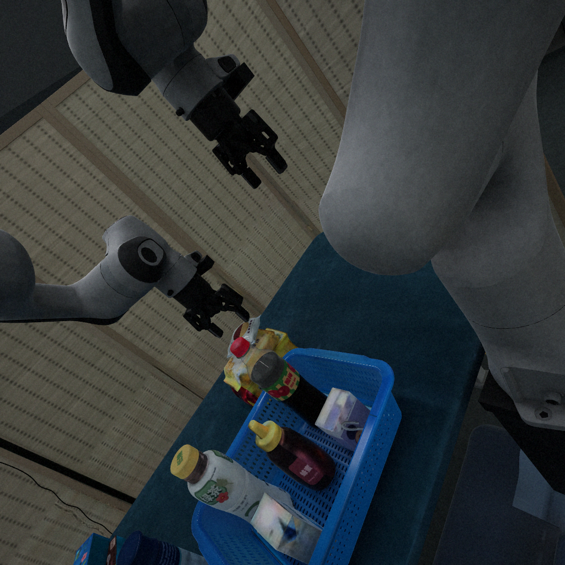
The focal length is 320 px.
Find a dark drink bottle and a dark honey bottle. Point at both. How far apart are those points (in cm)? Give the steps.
Dark drink bottle: at (282, 374), depth ≈ 52.6 cm
Dark honey bottle: at (308, 456), depth ≈ 48.2 cm
Difference across the image ≈ 11.7 cm
Depth difference = 52.6 − 48.2 = 4.4 cm
Straight-line distance = √(difference across the image² + depth difference²) = √(11.7² + 4.4²) = 12.5 cm
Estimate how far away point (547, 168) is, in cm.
89.8
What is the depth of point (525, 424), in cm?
44.0
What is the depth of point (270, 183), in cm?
150.8
